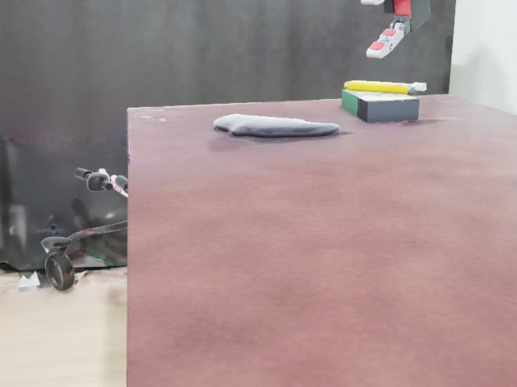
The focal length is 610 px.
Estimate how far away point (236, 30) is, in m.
2.364
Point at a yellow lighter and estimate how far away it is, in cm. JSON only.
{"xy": [422, 86], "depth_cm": 70.1}
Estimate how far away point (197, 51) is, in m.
2.296
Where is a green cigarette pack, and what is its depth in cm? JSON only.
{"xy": [390, 111], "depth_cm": 67.1}
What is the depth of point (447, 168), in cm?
48.8
